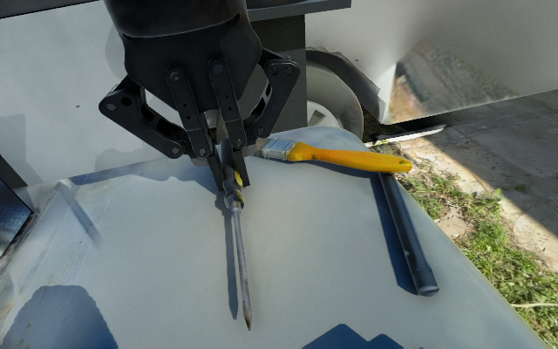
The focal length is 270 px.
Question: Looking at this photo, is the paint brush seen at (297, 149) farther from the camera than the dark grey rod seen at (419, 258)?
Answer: Yes.

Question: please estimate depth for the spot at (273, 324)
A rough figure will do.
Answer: About 6 inches.

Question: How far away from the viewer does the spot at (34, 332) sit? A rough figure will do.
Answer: About 7 inches.

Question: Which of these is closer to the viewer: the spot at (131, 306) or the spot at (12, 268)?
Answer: The spot at (131, 306).

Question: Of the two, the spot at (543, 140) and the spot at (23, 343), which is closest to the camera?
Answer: The spot at (23, 343).

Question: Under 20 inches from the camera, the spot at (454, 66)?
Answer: No.

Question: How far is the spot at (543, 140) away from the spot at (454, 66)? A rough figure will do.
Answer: About 36 inches.

